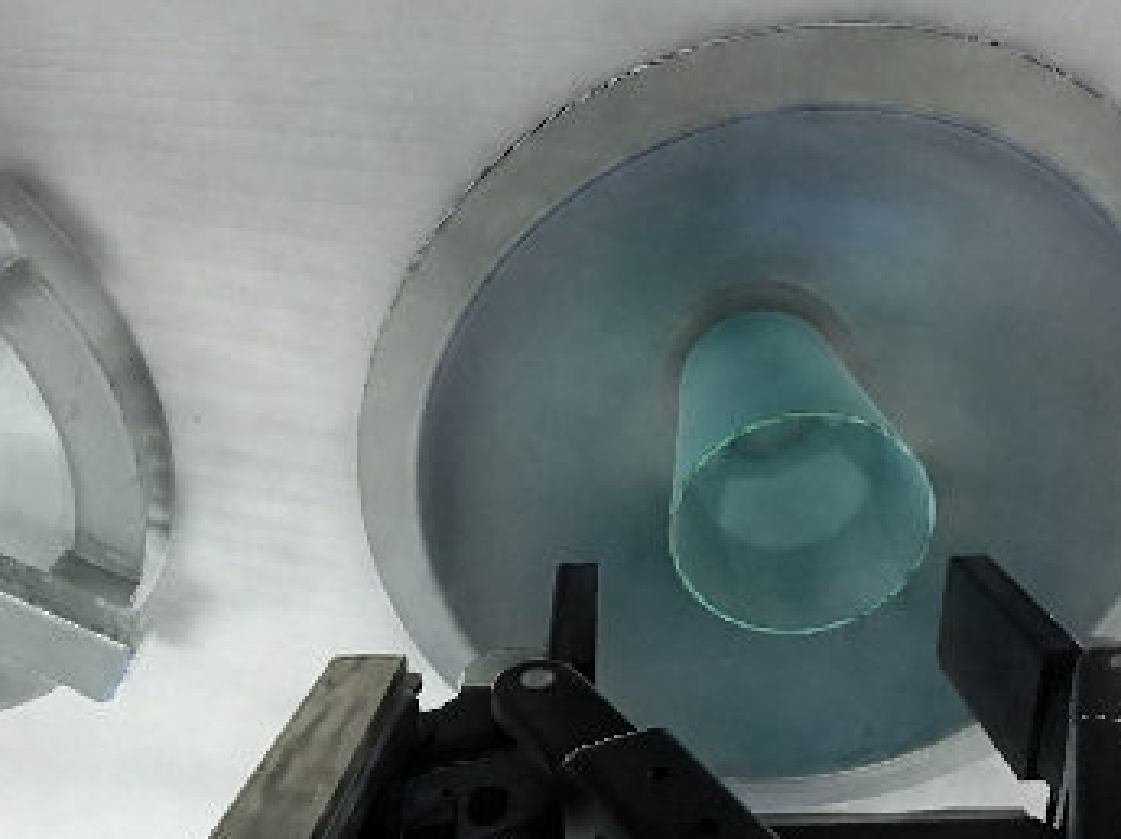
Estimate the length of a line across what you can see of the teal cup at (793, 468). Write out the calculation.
Actual size ~ 4.7 cm
Endpoints: (676, 563), (873, 405)
Apparent size = sqrt((873 - 676)**2 + (563 - 405)**2) = 253 px
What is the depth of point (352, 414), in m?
0.174
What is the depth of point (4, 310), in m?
0.151
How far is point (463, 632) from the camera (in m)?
0.197
